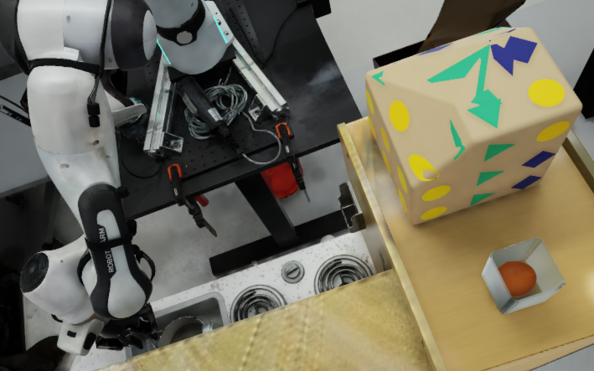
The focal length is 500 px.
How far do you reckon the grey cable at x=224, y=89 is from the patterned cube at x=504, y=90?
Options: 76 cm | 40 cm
76 cm
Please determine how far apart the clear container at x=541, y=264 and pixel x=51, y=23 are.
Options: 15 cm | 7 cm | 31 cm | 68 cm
68 cm
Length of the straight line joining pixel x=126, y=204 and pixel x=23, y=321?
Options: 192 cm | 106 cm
106 cm
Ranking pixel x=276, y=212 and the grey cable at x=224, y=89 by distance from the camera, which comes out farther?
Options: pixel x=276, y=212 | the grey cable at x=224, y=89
pixel x=276, y=212
